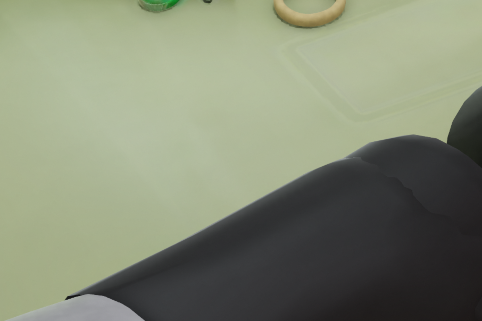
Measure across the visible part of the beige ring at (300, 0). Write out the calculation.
Real size ≈ 3.7 cm
Edge pixels: (273, 0), (345, 0)
Apparent size = 345 - 273 = 72 px
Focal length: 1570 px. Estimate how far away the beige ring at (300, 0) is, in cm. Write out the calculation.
Distance = focal length × real size / apparent size = 1570 × 3.7 / 72 = 80.7 cm
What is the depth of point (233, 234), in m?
0.397
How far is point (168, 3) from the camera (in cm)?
82.2
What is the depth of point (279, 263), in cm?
38.7
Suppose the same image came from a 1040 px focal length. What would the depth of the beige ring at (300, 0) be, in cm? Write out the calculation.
Distance = focal length × real size / apparent size = 1040 × 3.7 / 72 = 53.4 cm
